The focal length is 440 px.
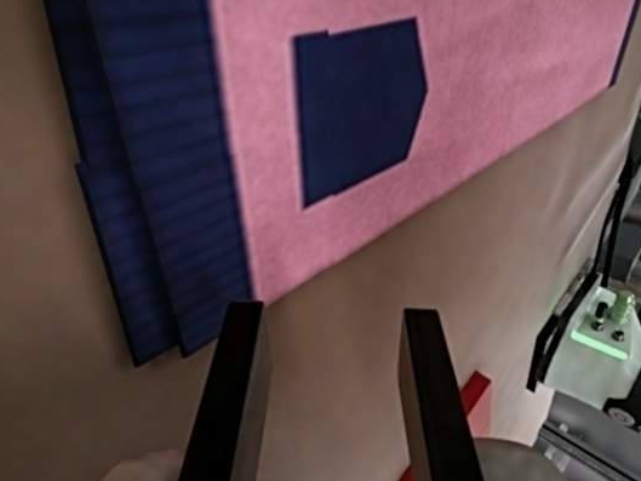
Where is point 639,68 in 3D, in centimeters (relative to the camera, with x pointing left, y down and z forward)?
(-39.2, -21.3, 50.7)

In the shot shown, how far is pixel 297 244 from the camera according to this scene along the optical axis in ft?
0.599

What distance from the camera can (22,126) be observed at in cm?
10.7

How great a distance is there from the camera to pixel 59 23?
9.9cm

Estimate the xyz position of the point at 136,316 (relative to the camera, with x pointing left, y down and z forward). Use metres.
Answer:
(0.060, 0.024, 0.148)

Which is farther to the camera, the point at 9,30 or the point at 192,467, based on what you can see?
the point at 9,30

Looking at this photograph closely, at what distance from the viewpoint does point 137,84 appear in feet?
0.368

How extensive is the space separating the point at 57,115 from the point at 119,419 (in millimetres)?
113

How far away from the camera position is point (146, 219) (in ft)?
0.428

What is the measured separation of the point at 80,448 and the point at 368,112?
0.164 meters

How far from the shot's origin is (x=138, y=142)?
119mm

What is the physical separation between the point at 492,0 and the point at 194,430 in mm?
233

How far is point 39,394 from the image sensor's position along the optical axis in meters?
0.142

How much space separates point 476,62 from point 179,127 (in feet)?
0.555

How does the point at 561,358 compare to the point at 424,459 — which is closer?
the point at 424,459

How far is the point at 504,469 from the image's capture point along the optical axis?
0.063 meters

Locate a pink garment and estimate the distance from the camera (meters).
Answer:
(404,21), 0.171 meters

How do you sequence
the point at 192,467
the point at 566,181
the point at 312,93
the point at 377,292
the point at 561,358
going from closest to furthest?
1. the point at 192,467
2. the point at 312,93
3. the point at 377,292
4. the point at 566,181
5. the point at 561,358
